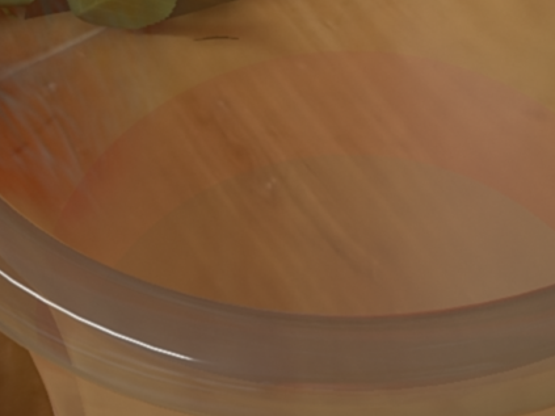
- sensor-to-point at (25, 415) distance: 267 mm
- the point at (32, 368) camera depth: 276 mm
- the point at (42, 410) to the point at (32, 368) dist: 13 mm
- Euclidean the point at (0, 337)–the point at (25, 415): 25 mm
